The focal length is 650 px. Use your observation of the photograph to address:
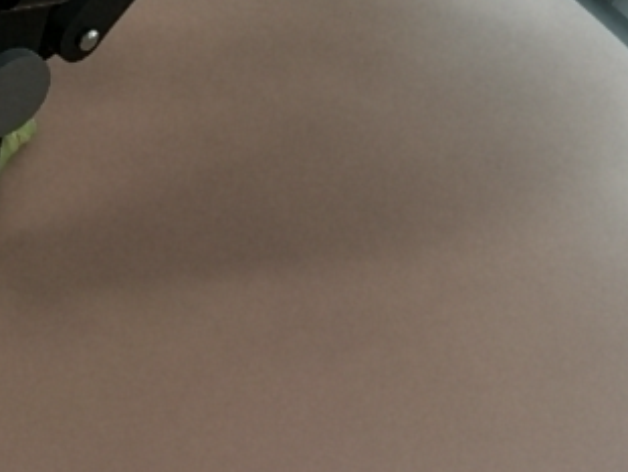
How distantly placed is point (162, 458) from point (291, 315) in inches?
2.54

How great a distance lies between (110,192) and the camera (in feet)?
0.650

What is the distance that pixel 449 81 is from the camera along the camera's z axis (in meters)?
0.375

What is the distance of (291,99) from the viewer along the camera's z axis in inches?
11.14

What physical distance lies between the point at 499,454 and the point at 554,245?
13.2 cm

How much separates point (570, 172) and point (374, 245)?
18.8 centimetres

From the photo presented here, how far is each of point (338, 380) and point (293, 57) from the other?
180mm

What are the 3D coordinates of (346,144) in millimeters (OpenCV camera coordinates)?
(14, -39, 276)

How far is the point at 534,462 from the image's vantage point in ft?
0.658

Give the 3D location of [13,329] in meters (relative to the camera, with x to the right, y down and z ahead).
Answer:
(-0.075, 0.024, 0.150)

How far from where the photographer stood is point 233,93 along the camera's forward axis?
0.267 metres

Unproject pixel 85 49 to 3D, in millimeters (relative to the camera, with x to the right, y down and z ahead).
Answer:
(-42, -36, 115)

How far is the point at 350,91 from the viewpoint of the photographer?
12.26 inches

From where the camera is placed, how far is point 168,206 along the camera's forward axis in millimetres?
205

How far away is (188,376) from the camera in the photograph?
16.6cm

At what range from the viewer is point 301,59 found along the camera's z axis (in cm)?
31.5
